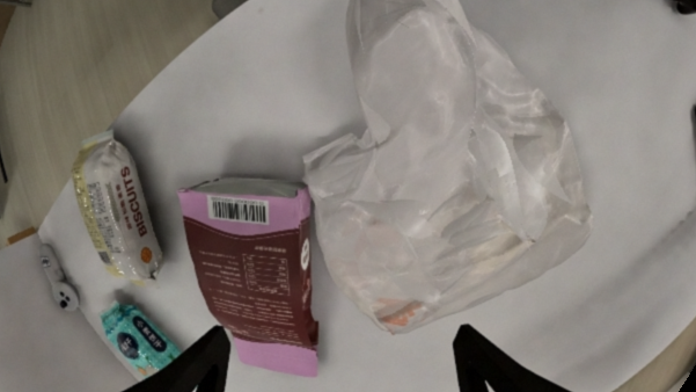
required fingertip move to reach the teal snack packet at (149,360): Left 0.235 m; down 0.219 m; forward 0.076 m
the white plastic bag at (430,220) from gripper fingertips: 0.104 m
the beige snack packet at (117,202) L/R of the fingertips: Left
